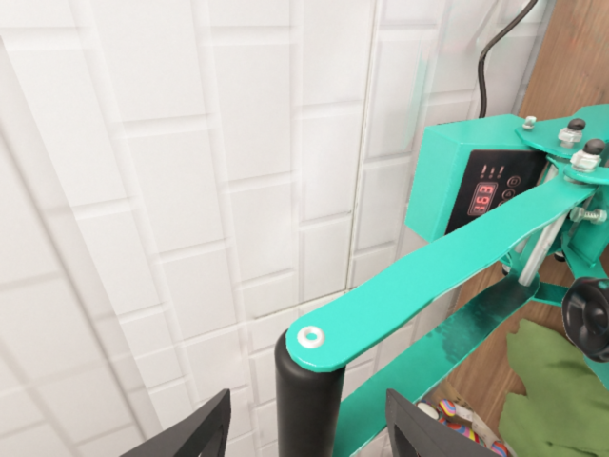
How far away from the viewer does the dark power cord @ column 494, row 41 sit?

383 mm

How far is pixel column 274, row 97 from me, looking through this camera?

370 mm

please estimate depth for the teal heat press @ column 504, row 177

302 mm

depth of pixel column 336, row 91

395 mm

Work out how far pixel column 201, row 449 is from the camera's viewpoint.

114 mm

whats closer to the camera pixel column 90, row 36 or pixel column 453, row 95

pixel column 90, row 36

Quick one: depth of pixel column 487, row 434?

750 mm

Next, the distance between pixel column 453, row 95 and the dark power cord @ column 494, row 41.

89 mm

